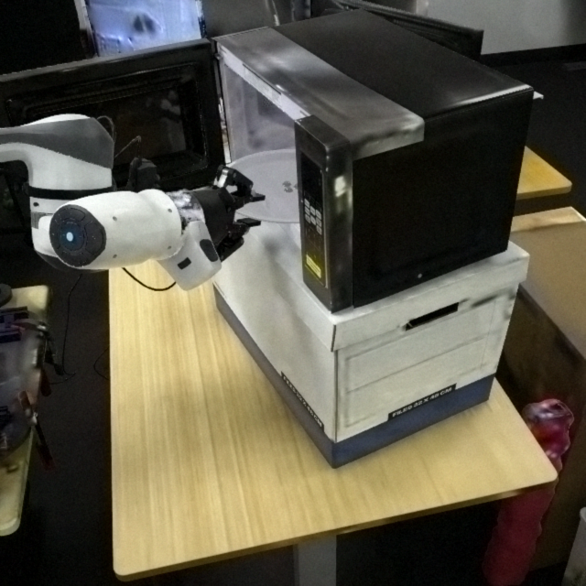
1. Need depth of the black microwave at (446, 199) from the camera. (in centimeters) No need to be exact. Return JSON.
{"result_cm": 87}
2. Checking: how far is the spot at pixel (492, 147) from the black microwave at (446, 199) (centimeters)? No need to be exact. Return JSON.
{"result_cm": 9}
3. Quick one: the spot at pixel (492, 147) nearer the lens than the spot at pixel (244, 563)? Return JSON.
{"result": true}
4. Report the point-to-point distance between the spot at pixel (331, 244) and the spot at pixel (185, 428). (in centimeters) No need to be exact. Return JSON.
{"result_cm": 51}
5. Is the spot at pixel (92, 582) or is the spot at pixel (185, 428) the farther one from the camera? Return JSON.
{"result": "spot at pixel (92, 582)"}
